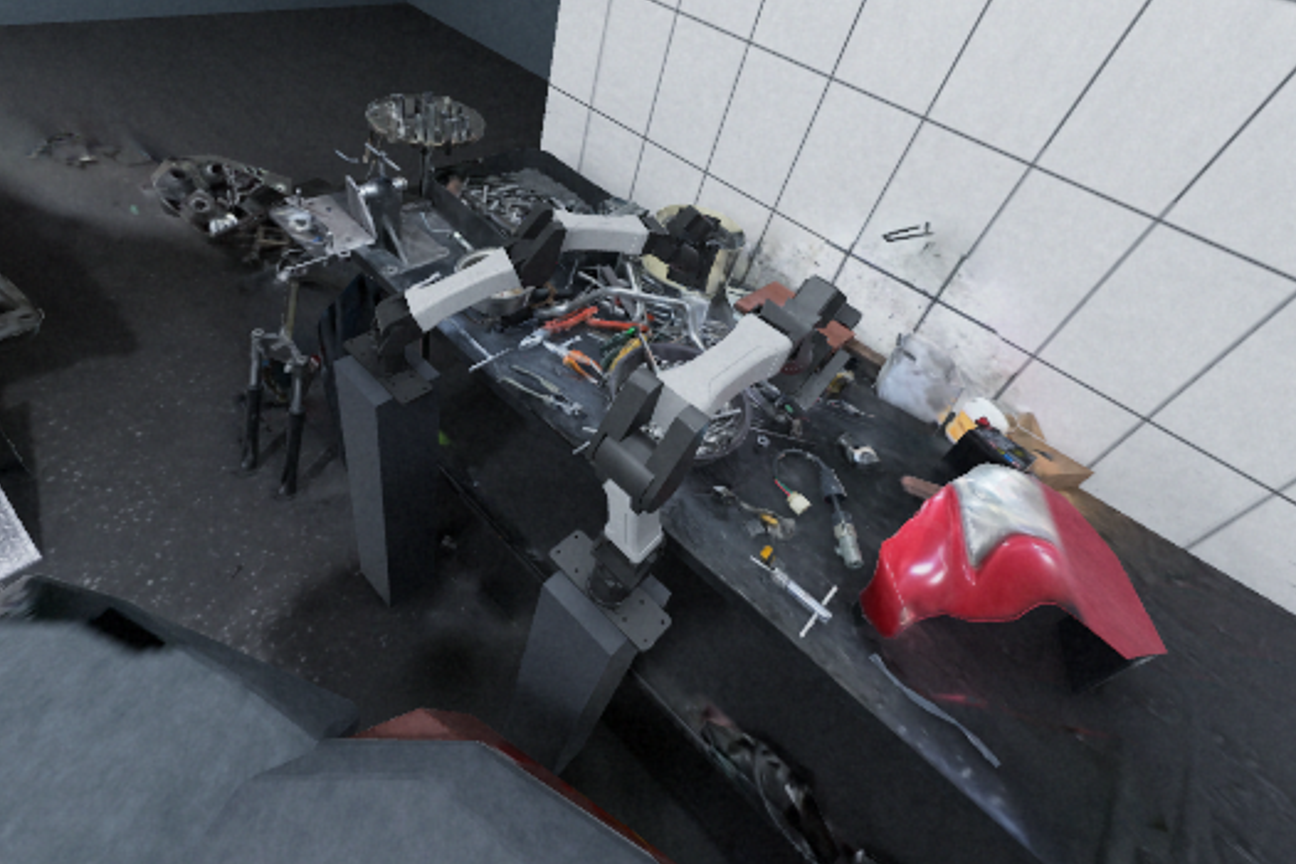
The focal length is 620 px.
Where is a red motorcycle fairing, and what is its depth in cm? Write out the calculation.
Position in the image: (986, 564)
Endpoints: (894, 535), (1147, 613)
Size in the image = √((1147 − 894)² + (613 − 535)²) = 265 px
Actual size ≈ 38.7 cm
Distance = focal length × actual size / size in the image = 620 × 38.7 / 265 = 90.5 cm
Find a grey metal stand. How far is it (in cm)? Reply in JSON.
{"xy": [381, 213], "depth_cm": 138.6}
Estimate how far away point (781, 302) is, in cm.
146.6
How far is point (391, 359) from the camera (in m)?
1.130
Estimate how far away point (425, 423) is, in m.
1.256
